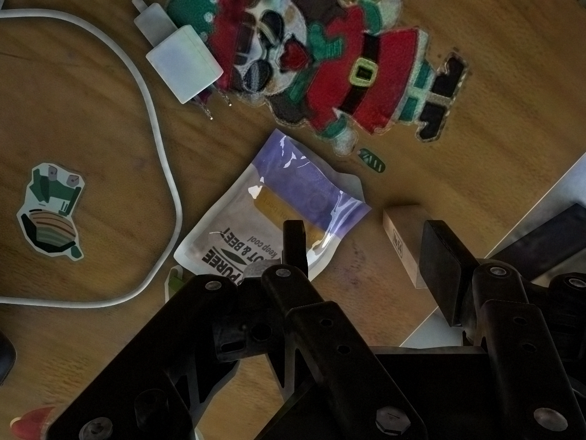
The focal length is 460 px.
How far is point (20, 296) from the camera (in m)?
0.310
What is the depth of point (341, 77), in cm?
26.0
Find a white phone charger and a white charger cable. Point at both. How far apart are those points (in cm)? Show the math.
White phone charger: at (187, 54), depth ≈ 22.6 cm
White charger cable: at (2, 300), depth ≈ 26.8 cm
Gap in the image plane ≈ 17.3 cm
Depth gap = 26.8 − 22.6 = 4.2 cm
Total distance = √(gap in the image plane² + depth gap²) = √(17.3² + 4.2²) = 17.8 cm
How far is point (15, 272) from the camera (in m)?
0.302
